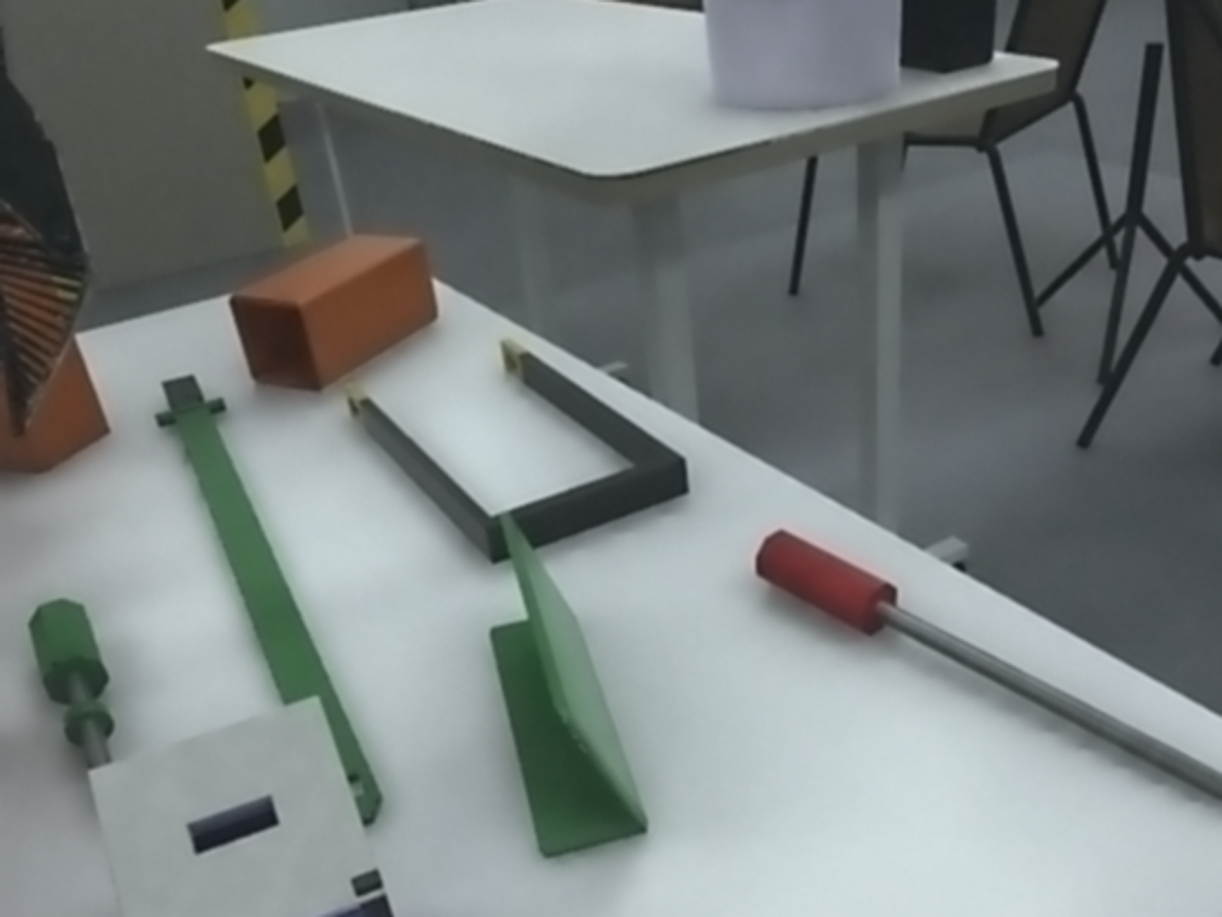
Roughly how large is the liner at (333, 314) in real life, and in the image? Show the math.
Real size ≈ 9.7 cm
Edge pixels: (245, 358), (428, 267)
Size in the image = √((428 − 245)² + (358 − 267)²) = 204 px
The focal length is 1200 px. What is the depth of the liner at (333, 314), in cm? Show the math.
Distance = focal length × real size / size in the image = 1200 × 9.7 / 204 = 57.1 cm
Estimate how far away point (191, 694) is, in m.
0.35
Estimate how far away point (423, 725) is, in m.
0.33
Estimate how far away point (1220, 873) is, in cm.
26.3
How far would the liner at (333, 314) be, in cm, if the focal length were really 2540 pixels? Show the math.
Distance = focal length × real size / size in the image = 2540 × 9.7 / 204 = 120.8 cm
